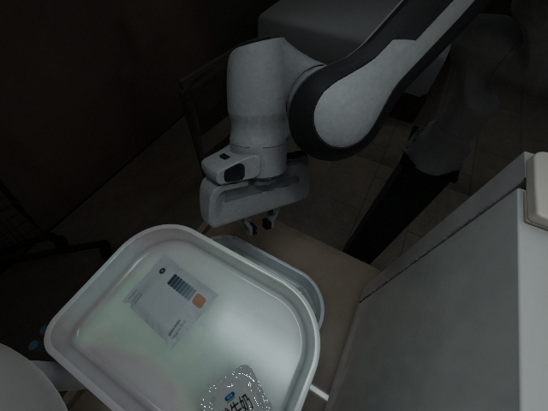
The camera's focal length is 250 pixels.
| the white packet near (181, 297) camera range | 0.397 m |
| point (417, 149) depth value | 0.834 m |
| point (373, 89) depth estimate | 0.250 m |
| farther from lens, point (317, 174) or point (314, 230) | point (317, 174) |
| point (539, 88) depth | 0.561 m |
| camera range to point (252, 163) | 0.356 m |
| range to point (350, 318) | 0.599 m |
